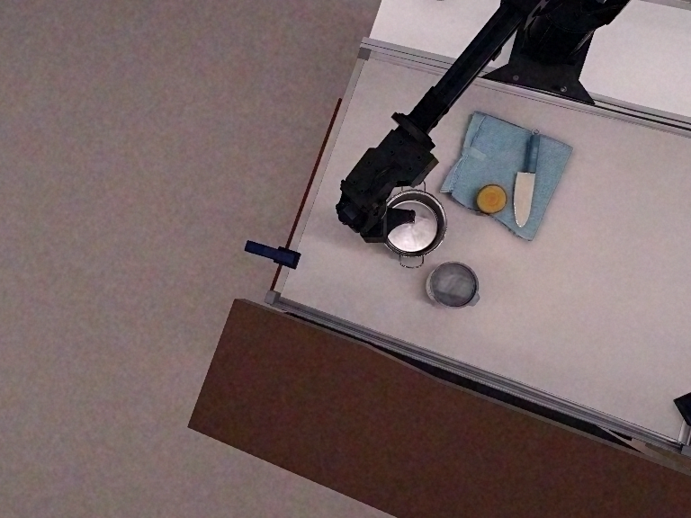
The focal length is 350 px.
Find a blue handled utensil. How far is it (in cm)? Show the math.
Location: (526, 193)
Endpoints: (518, 226), (532, 129)
Size in pixels = sqrt((532 - 518)^2 + (226 - 129)^2) = 98 px
Physical size ≈ 14.8 cm
Distance from the camera = focal length * physical size / size in pixels = 350 * 14.8 / 98 = 52.9 cm
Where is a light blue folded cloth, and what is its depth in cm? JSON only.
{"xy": [478, 163], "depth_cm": 54.3}
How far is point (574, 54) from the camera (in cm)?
54.3
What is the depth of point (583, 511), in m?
0.386
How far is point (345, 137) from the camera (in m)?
0.583
